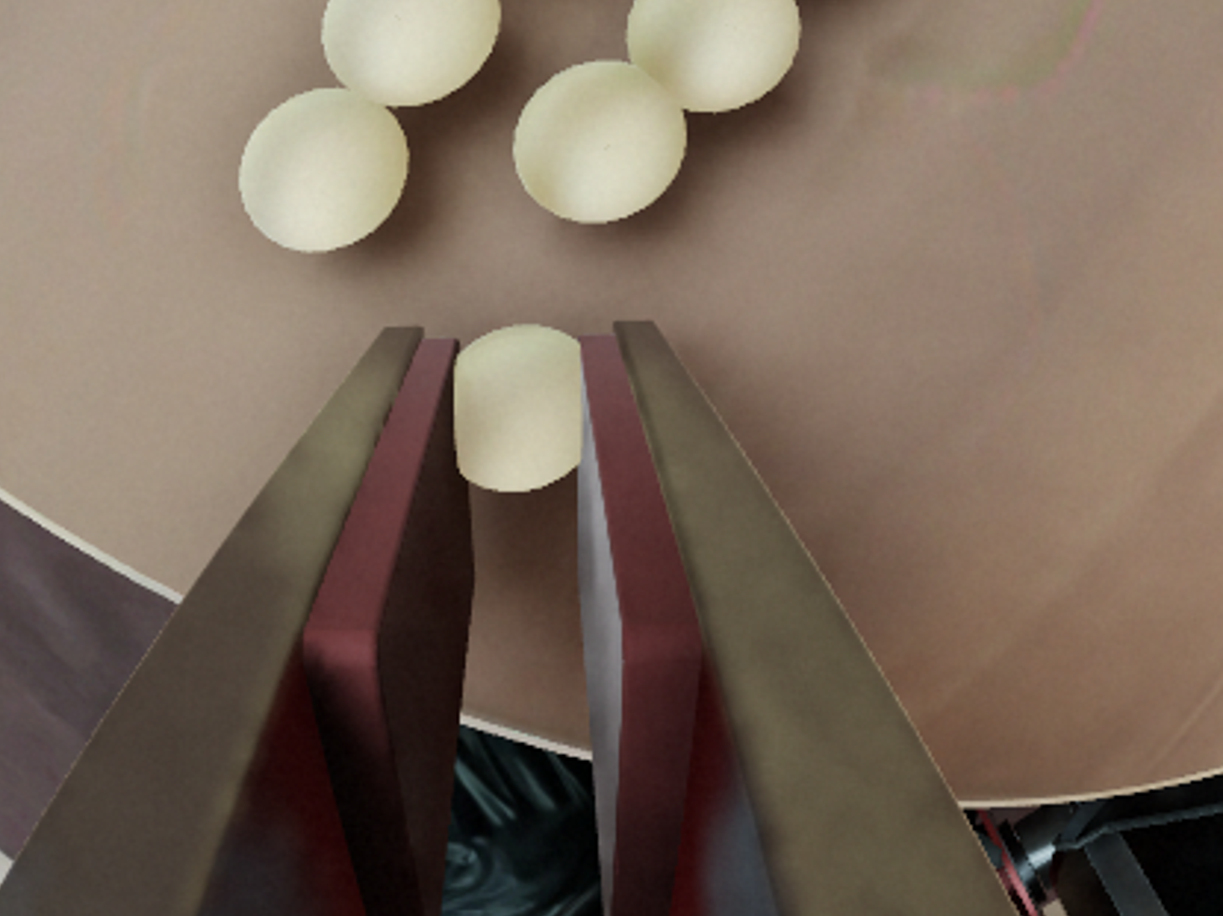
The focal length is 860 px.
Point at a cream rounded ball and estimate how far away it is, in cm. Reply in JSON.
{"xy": [514, 390], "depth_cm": 6.2}
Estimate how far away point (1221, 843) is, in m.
0.361
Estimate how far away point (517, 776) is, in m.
0.427
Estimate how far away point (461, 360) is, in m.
0.065
